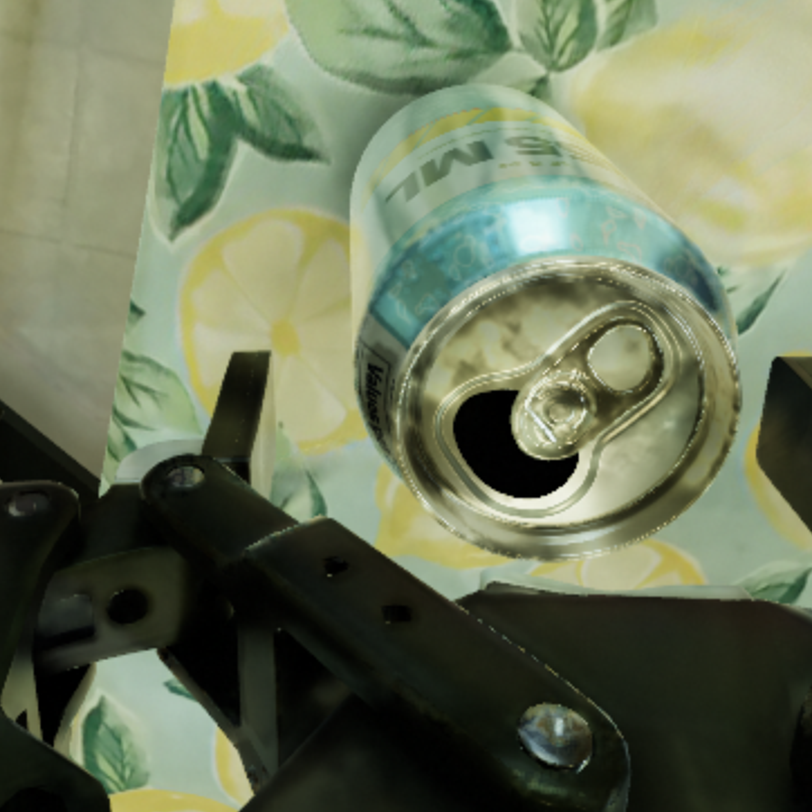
Q1. More than 89 mm wide: is that true of the soda can? Answer yes or no.
A1. no

